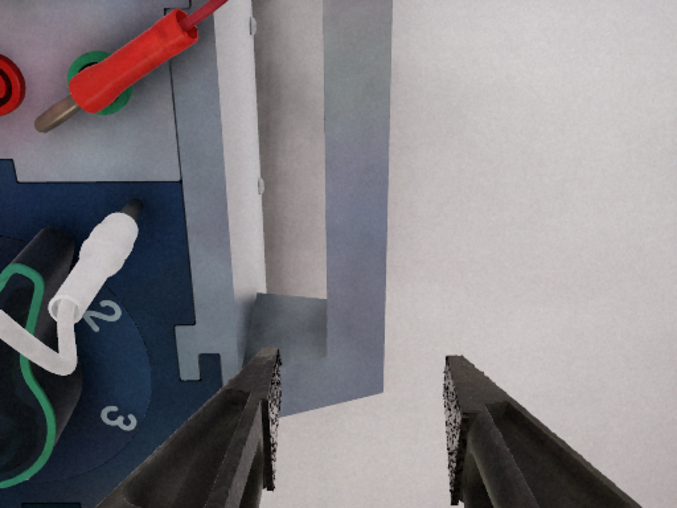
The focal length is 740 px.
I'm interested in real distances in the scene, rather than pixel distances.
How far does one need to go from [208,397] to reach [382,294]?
54mm

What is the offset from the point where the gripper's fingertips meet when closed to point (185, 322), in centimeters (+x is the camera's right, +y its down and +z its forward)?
(-4.3, -0.8, 2.5)

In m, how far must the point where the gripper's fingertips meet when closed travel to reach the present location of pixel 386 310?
0.116

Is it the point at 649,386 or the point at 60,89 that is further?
the point at 649,386

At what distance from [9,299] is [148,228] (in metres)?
0.034

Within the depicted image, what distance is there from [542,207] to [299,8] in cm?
10.6

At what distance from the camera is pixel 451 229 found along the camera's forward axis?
0.261 meters

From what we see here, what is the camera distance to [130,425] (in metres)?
0.197

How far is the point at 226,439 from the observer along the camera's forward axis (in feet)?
0.419

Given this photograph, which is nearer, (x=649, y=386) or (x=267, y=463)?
(x=267, y=463)

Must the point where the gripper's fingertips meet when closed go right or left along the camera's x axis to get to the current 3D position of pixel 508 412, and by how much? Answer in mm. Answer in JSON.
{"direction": "right", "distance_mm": 26}

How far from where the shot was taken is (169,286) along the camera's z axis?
180 millimetres

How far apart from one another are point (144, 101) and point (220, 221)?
32mm

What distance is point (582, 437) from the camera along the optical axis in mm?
299

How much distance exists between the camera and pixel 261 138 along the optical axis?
9.74 inches

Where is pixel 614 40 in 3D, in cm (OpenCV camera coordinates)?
(8.7, -6.7, 23.5)

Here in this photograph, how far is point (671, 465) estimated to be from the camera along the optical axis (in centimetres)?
30.5

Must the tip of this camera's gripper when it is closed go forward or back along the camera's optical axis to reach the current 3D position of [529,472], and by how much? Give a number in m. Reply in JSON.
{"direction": "back", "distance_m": 0.038}

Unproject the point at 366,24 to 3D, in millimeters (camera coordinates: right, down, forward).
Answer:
(6, -48, 155)

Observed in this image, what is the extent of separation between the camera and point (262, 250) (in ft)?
0.826

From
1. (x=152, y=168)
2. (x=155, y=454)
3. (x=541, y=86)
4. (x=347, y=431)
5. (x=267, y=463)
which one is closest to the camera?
(x=155, y=454)

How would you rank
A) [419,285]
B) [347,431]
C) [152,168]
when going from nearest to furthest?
[152,168] → [419,285] → [347,431]

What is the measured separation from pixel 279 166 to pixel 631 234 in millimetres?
126

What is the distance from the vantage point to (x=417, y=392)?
0.951 ft

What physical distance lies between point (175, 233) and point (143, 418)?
55 mm

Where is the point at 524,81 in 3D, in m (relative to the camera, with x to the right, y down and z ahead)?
(0.060, -0.056, 0.240)

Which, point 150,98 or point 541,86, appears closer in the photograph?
point 150,98
